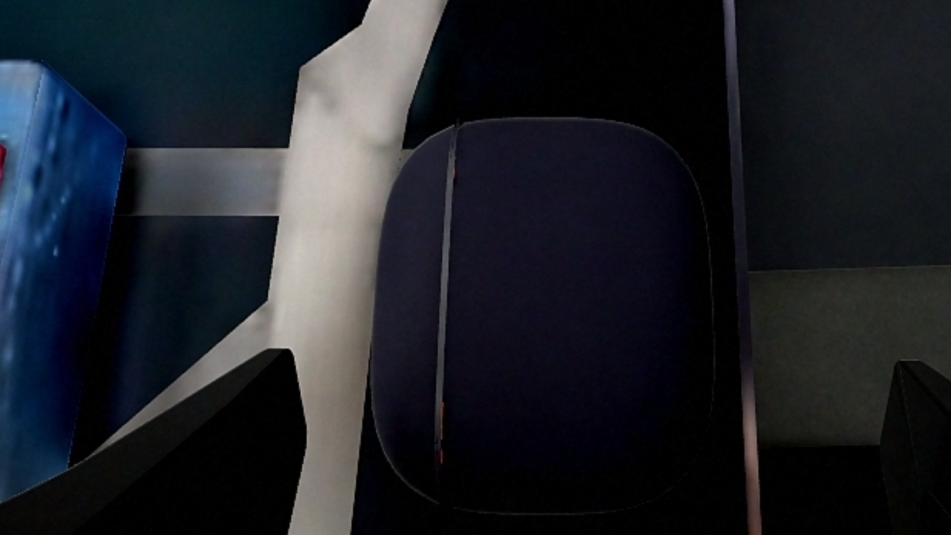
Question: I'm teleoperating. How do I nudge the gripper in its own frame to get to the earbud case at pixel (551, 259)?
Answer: 0.6 centimetres to the left / 0.2 centimetres up / 2.4 centimetres forward

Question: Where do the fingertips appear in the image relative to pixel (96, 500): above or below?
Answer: Above

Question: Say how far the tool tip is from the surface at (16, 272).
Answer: ~8.1 centimetres

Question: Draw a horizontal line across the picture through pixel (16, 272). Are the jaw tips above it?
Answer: No

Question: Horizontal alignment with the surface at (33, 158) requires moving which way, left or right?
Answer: Left

